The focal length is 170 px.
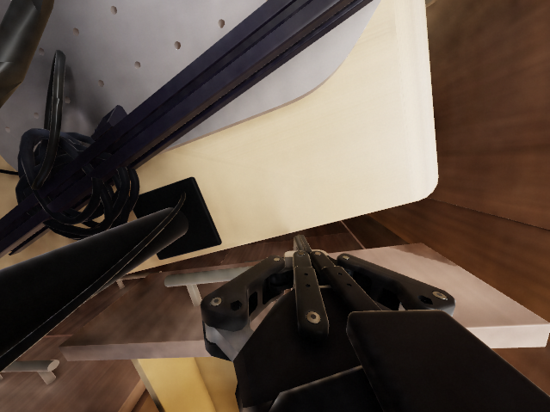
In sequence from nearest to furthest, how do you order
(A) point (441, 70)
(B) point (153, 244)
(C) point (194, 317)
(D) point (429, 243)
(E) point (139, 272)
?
(B) point (153, 244) → (C) point (194, 317) → (A) point (441, 70) → (D) point (429, 243) → (E) point (139, 272)

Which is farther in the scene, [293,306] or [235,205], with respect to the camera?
[235,205]

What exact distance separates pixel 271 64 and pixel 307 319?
0.17 m

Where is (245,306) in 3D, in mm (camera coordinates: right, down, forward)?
(-13, 46, 76)

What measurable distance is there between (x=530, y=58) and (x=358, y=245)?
38.1 cm

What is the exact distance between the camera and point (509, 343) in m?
0.11

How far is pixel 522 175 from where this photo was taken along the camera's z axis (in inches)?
7.47

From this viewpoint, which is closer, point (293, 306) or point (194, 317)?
point (293, 306)

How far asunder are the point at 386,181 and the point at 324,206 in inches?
2.47

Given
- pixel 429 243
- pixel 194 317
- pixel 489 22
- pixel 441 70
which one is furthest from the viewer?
pixel 429 243

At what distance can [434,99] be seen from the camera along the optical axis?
284mm

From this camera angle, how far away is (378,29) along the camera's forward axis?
0.432 feet

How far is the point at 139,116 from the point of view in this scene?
12.9 cm

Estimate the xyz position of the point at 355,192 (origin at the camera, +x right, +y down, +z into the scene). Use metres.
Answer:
(0.080, -0.014, 0.164)

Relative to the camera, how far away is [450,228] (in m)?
0.29

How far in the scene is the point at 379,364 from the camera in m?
0.03

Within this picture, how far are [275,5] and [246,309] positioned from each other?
17.7 centimetres

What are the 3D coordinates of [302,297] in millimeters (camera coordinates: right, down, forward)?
(13, 42, 75)

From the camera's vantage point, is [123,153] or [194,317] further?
[194,317]

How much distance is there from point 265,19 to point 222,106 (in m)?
0.06

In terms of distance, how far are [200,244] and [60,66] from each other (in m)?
0.18

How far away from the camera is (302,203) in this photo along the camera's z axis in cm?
17.2

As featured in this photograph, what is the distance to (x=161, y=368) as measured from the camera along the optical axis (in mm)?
217
